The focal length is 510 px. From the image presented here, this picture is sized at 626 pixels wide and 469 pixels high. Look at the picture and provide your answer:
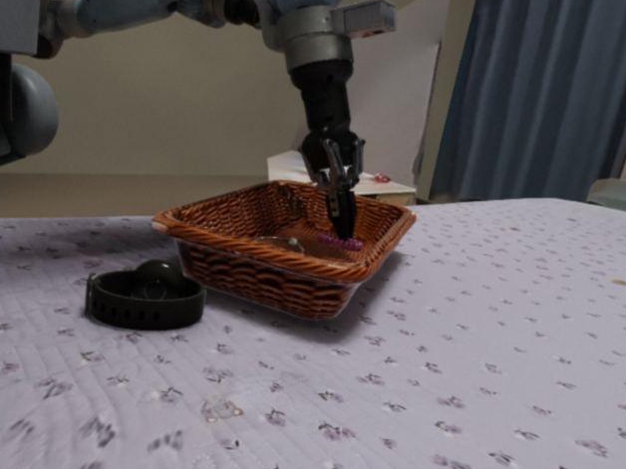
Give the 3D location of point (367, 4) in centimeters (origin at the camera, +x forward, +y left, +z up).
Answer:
(50.2, -5.4, 22.8)

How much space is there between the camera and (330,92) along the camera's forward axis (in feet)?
1.771

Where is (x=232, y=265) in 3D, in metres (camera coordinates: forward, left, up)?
(0.423, 0.067, -0.026)

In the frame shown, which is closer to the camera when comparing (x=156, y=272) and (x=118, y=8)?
(x=156, y=272)

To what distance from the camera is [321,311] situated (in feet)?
1.355

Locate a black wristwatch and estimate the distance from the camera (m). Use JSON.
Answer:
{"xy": [156, 297], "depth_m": 0.396}

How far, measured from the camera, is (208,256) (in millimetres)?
428

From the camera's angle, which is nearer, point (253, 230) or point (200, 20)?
point (253, 230)

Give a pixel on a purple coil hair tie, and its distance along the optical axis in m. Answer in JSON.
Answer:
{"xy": [323, 237], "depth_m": 0.551}

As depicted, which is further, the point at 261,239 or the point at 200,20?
the point at 200,20

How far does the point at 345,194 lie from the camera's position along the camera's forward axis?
565mm

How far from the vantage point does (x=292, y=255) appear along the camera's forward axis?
38.9 cm

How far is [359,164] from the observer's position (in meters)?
0.585

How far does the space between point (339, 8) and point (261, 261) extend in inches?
11.28

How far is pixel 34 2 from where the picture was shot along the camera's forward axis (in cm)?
67.7

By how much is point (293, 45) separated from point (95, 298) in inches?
12.94

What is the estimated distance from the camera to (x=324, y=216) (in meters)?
0.661

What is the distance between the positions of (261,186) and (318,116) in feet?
0.402

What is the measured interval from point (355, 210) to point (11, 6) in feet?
1.668
